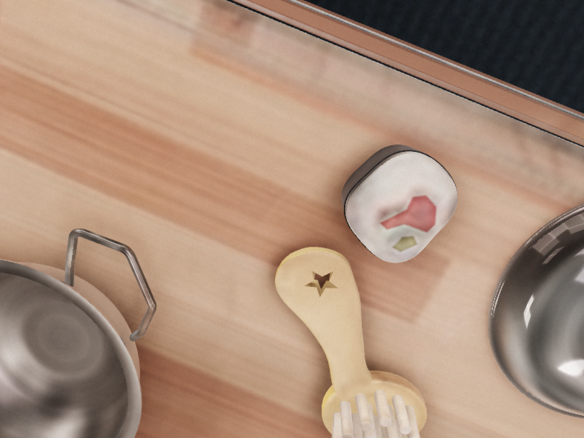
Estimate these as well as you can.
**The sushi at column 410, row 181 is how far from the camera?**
117 millimetres.

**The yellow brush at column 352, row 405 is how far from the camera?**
151 millimetres.

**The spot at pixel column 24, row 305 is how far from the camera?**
163 millimetres.

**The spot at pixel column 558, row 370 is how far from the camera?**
142 millimetres.

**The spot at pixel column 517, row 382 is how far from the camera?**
154 millimetres.

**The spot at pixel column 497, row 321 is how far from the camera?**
147 millimetres.

